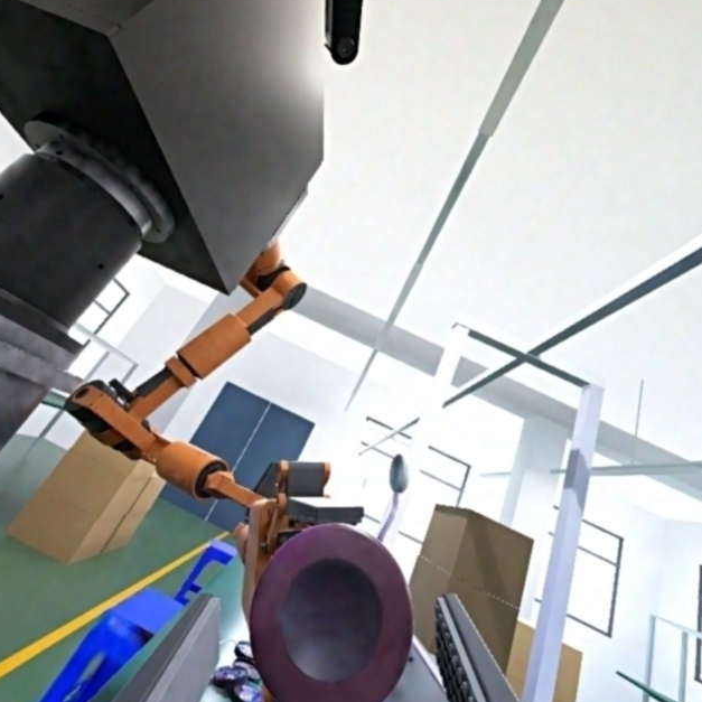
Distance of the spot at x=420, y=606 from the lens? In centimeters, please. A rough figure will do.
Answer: 160
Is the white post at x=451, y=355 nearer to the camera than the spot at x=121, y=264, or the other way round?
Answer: spot at x=121, y=264
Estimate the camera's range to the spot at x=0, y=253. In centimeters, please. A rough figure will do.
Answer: 24
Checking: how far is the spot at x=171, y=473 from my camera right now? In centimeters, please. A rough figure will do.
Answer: 50
